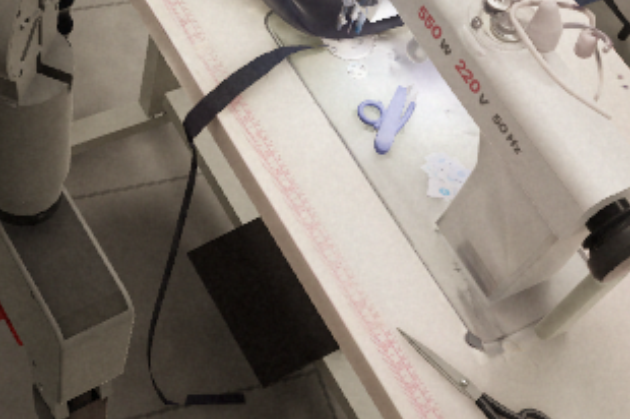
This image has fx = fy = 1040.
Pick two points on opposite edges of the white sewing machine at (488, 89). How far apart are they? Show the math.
Real span: about 28.9 cm
Endpoints: (361, 171), (595, 22)
Span in the image = sqrt((595 - 361)^2 + (171 - 22)^2) = 277 px
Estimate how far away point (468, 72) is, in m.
1.015
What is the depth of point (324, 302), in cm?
110.2
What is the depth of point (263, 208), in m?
1.154
